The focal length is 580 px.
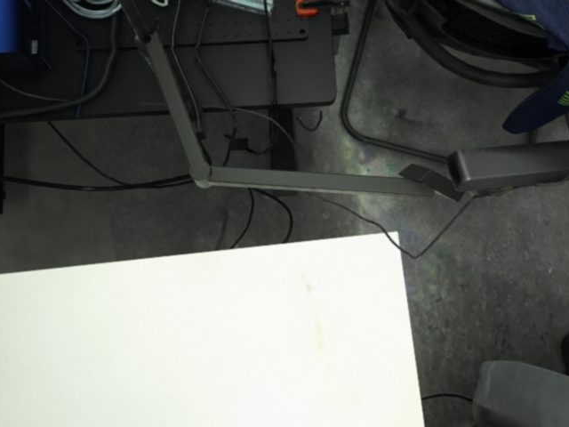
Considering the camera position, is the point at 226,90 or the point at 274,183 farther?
the point at 226,90

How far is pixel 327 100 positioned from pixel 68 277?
587mm

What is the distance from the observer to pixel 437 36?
1365mm

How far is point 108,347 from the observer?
1.05 meters

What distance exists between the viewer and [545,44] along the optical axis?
1306 millimetres

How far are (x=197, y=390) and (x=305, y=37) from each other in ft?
2.26

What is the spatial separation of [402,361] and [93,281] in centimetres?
58.0

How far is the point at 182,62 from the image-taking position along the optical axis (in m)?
1.13

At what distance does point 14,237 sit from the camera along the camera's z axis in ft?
6.01

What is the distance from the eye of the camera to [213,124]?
1881 millimetres

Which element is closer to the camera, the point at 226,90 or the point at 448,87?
the point at 226,90

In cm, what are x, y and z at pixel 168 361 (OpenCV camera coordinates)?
(-20.8, 26.6, 104.3)

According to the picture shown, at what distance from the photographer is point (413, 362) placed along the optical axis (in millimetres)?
1035

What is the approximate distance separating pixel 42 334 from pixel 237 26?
2.235ft

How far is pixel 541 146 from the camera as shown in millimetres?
617

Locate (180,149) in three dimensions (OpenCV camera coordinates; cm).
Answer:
(-33.3, -20.5, 186.9)

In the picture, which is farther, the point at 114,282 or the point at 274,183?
the point at 114,282
